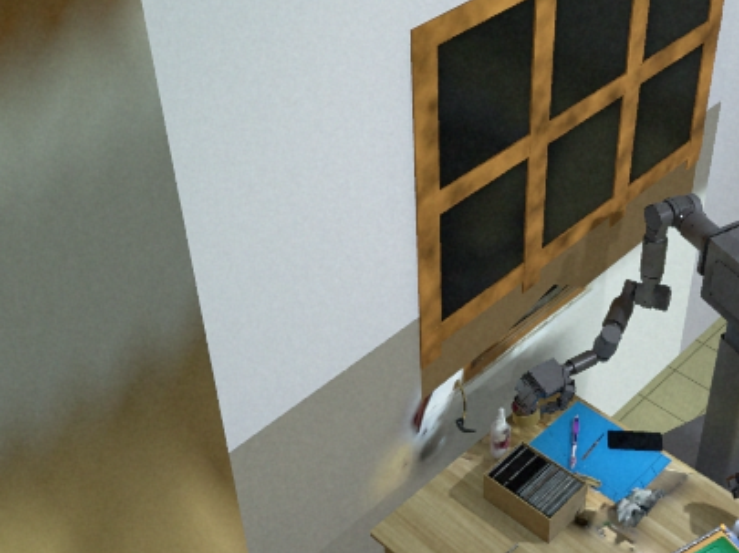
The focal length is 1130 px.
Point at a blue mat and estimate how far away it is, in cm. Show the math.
Pixel: (597, 466)
Opposite edges: (554, 421), (647, 483)
Apparent span = sqrt((647 - 554)^2 + (483 - 421)^2) = 112 px
True span: about 34.0 cm
Distance = focal length * true span / apparent span = 1130 * 34.0 / 112 = 343.0 cm
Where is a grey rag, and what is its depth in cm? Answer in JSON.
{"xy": [632, 506], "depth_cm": 312.8}
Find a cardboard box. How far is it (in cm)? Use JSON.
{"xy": [570, 508], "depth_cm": 309.4}
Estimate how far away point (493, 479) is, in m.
3.138
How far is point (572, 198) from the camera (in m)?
3.497
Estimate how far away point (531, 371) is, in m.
3.359
